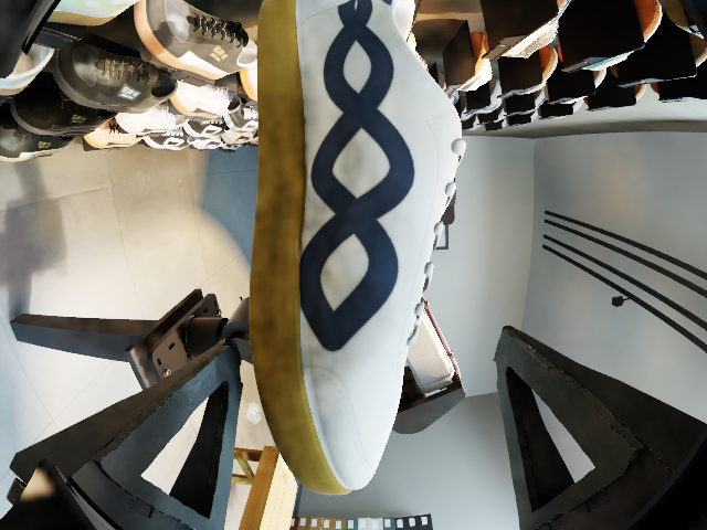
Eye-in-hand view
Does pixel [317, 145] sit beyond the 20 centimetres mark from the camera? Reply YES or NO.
NO.

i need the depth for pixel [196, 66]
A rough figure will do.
About 34 centimetres.

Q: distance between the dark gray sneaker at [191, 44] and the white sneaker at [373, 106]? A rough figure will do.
About 36 centimetres.

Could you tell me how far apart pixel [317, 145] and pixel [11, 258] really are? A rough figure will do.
About 97 centimetres.

